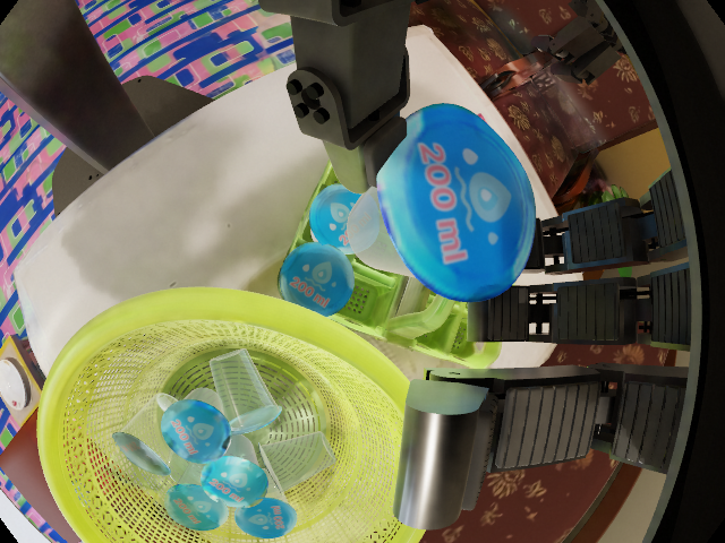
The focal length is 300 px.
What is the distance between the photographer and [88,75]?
0.836 ft

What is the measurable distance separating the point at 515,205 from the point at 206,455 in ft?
1.047

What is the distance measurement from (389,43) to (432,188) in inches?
1.83

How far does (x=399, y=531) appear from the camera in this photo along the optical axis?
22.4 centimetres

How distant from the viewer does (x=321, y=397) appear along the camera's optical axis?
0.349 metres

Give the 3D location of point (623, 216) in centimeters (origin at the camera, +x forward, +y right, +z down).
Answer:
(9.3, 11.1, -2.3)

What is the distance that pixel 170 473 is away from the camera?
21.1 centimetres

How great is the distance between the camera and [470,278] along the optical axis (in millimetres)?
95

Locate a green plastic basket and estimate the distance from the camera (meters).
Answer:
(305, 333), 0.188 meters

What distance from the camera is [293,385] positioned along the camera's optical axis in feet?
1.118

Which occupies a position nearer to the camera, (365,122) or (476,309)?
(365,122)

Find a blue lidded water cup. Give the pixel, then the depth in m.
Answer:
[419,212], 0.089 m

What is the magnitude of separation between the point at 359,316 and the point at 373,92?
12.53 inches

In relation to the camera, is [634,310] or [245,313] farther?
[245,313]

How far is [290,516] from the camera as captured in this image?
0.251 metres

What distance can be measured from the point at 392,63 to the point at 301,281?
225mm

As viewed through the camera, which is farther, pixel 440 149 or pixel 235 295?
pixel 235 295

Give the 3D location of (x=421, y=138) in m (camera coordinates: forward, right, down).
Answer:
(0.091, 0.019, -0.043)

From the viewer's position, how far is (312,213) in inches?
10.94
